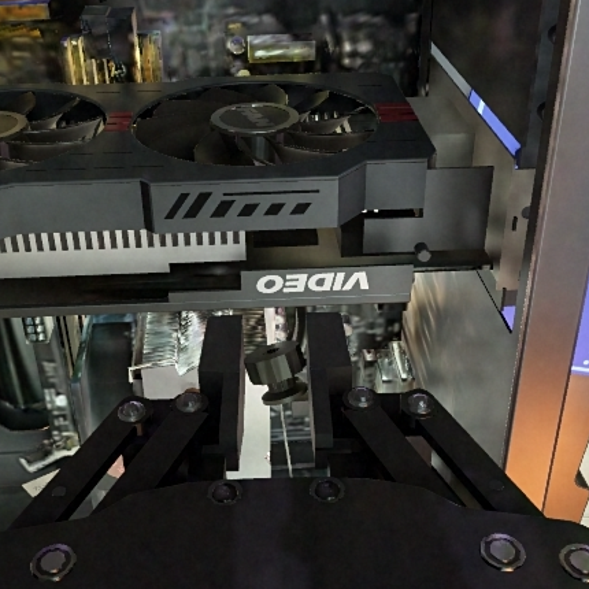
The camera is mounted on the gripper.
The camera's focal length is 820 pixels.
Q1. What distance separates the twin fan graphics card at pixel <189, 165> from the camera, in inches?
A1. I'd estimate 8.8 inches.

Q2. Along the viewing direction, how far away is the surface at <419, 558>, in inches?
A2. 4.4 inches, roughly.

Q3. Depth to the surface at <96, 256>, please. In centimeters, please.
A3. That's 23.0 centimeters.

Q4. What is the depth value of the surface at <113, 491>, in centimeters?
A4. Roughly 12.9 centimeters.

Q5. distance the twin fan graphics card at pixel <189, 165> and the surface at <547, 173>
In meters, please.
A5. About 0.099 meters apart.

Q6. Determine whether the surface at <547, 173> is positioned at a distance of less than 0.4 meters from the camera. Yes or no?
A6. yes

